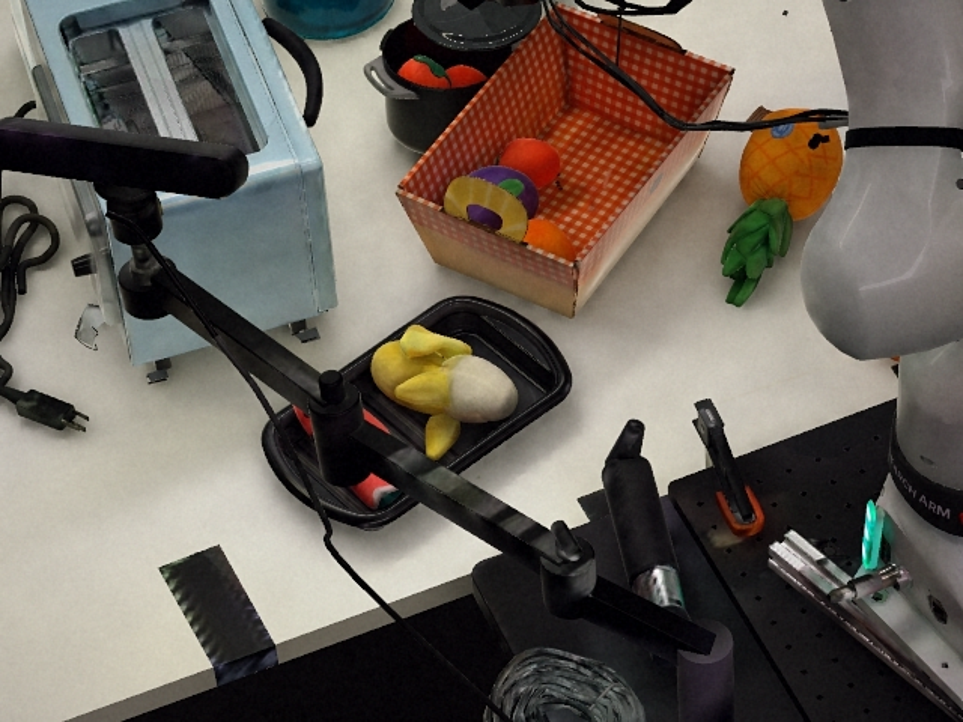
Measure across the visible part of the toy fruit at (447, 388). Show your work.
Actual size ≈ 9.3 cm
Opposite edges: (406, 330), (472, 422)
Size in pixels = √((472 − 406)² + (422 − 330)²) = 113 px
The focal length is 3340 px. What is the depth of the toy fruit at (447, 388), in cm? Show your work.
Depth = focal length × actual size / size in pixels = 3340 × 9.3 / 113 = 274.9 cm
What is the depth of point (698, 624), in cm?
205.6
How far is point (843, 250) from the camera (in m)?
2.147
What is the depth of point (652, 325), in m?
2.803
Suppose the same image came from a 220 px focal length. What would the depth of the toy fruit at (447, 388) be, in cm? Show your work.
Depth = focal length × actual size / size in pixels = 220 × 9.3 / 113 = 18.1 cm
